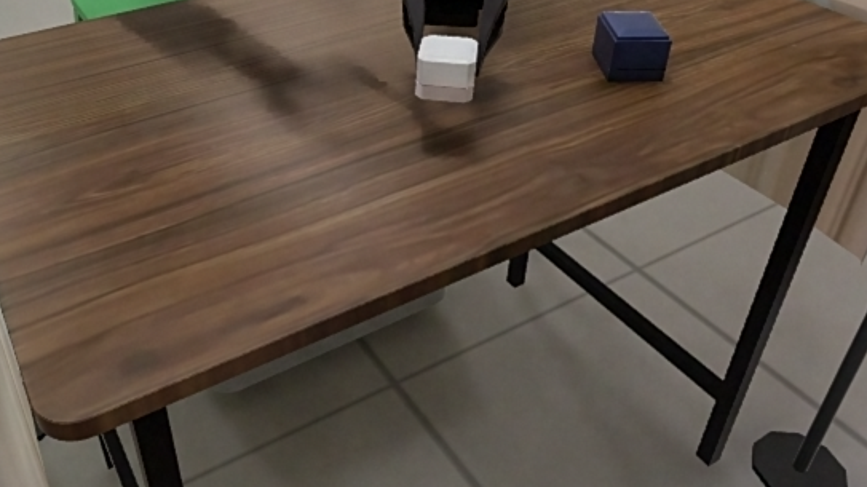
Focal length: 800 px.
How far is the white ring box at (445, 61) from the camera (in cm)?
72.5
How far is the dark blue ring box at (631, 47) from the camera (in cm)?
87.2
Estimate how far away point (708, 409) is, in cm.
138.2
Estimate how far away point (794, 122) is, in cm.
76.9
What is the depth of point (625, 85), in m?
0.834
